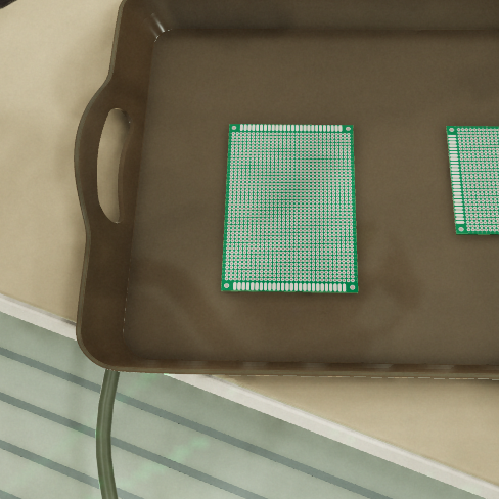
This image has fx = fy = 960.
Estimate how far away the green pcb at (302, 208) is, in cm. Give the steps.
Actual size ≈ 8.0 cm
Edges: (225, 207), (355, 209)
Apparent size = √((355 − 225)² + (209 − 207)²) = 130 px
Depth = focal length × actual size / apparent size = 960 × 8.0 / 130 = 59.1 cm
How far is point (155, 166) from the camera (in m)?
0.611
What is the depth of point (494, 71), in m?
0.644
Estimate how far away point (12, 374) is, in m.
0.692
